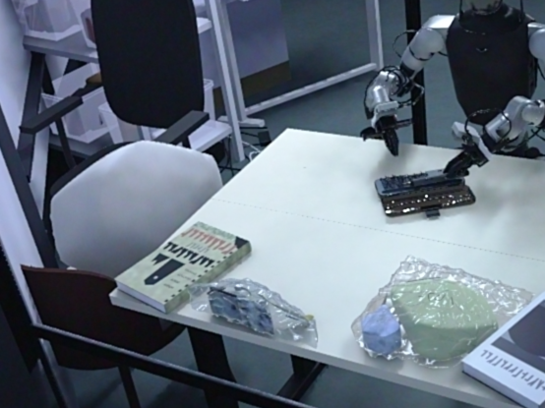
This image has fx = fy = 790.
Operator: Pixel [305, 222] and the clear plastic bag at [257, 298]: distance? Answer in feet. Return JSON.
Robot: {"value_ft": 1.3}
Operator: When you look at this picture and think about how far things are from the camera, which would you say is nearer, the clear plastic bag at [257, 298] or pixel [141, 137]? Return JSON.
Robot: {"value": "clear plastic bag at [257, 298]"}
Operator: What's the z-distance of pixel [112, 104] from the camera? Answer in feet. Return JSON.
Robot: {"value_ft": 9.8}
